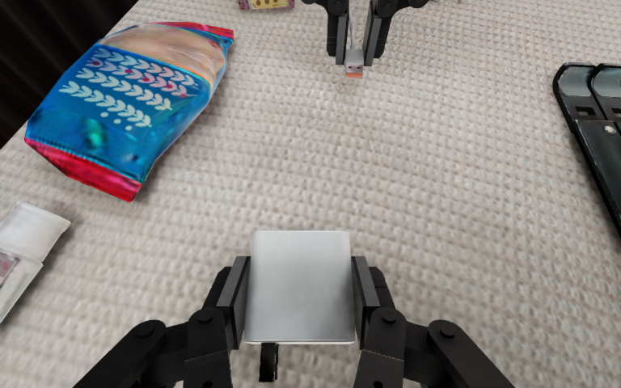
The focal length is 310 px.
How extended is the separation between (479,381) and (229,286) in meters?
0.091

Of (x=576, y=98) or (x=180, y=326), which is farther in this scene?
(x=576, y=98)

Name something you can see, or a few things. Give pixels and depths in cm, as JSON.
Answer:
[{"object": "usb plug", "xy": [355, 65], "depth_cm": 21.9}, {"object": "white power adapter", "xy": [313, 269], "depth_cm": 14.1}]

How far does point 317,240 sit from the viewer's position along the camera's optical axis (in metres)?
0.148

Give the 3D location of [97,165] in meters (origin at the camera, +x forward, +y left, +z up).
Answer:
(0.213, 0.147, 0.020)

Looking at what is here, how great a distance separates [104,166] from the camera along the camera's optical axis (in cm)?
21.2

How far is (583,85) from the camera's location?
27.3cm

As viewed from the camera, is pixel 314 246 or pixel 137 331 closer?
pixel 137 331

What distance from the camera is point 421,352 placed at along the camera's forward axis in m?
0.102

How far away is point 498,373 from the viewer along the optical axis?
0.089 metres

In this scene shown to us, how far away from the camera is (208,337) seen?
10.1 centimetres

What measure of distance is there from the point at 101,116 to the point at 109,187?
0.049 metres

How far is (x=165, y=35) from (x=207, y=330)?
255 millimetres

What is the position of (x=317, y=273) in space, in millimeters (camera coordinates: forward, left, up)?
(140, -3, -36)

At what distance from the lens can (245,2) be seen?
0.332 metres

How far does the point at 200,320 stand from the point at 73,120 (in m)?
0.193

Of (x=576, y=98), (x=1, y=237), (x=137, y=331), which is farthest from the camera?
(x=576, y=98)

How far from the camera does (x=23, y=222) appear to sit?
0.187 meters
